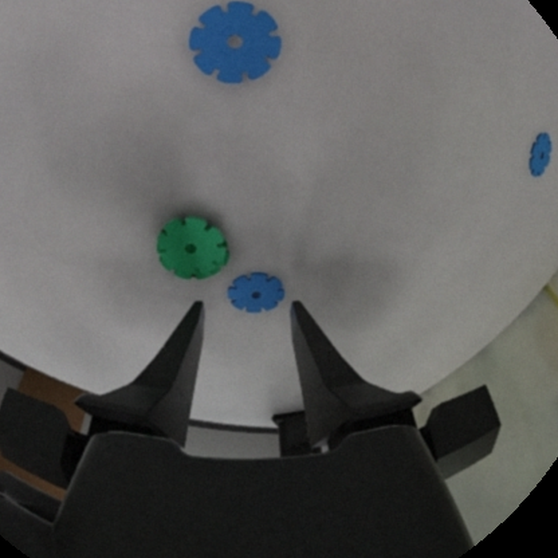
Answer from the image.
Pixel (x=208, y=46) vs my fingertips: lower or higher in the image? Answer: higher
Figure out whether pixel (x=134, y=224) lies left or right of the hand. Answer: left
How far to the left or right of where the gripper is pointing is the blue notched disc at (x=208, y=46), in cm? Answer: left: 1.5
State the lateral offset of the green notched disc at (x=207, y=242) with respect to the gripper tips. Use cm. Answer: left: 1.9
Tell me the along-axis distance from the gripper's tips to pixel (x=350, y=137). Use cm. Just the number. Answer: 1.6
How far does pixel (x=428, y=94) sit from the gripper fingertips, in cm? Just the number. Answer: 13.8
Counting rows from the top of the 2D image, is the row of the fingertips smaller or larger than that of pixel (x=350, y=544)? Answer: smaller
